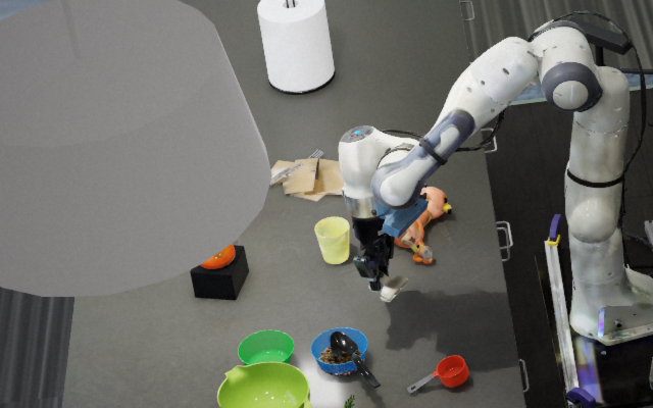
Q1. Estimate the distance from the camera to point (309, 59).
A1. 523 cm or so.

Q2. Using depth, how far is the red measuring cup at (447, 370) from the black spoon at (345, 344)?
A2. 23 cm

Q3. How far from the camera would you say the red measuring cup at (447, 370) is?
A3. 436 cm or so.

Q4. the black spoon at (345, 344) or the paper towel roll at (302, 27) nearer to camera
A4. That's the black spoon.

Q5. Checking: how far is point (447, 325) from my camera right now?
A5. Estimated at 449 cm.

Q6. Check whether point (335, 29) lies at a greater depth than the yellow cup at (338, 241). (Y/N)
A6. Y

Q7. depth from camera for point (245, 385)
A7. I'd say 434 cm.

